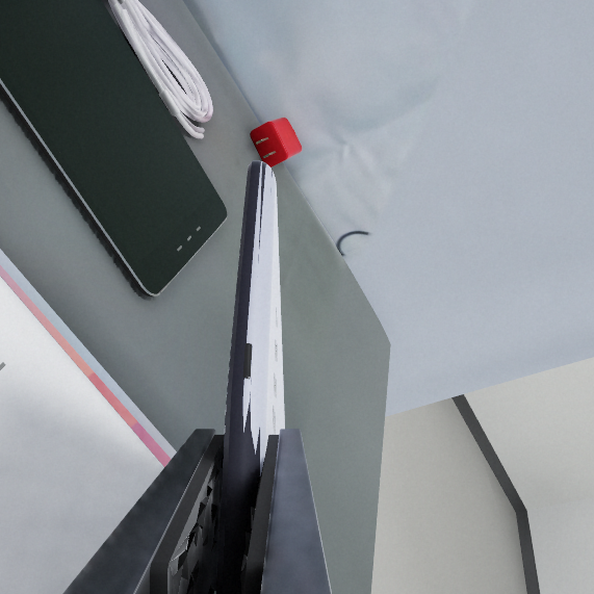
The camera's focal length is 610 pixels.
| the red charger plug seen at (278,132) depth beyond the white coiled cable seen at (149,50) | 11cm |
| greater camera distance (point (255,307), point (20,91)) | point (20,91) |
| farther from camera (point (126,19) vs point (229,123)) | point (229,123) |
